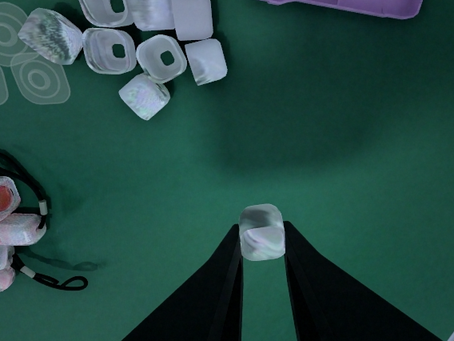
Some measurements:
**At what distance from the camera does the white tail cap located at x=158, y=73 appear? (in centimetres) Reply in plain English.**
Roughly 13.9 cm.

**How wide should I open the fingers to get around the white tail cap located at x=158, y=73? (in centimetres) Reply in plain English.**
2.1 cm wide.

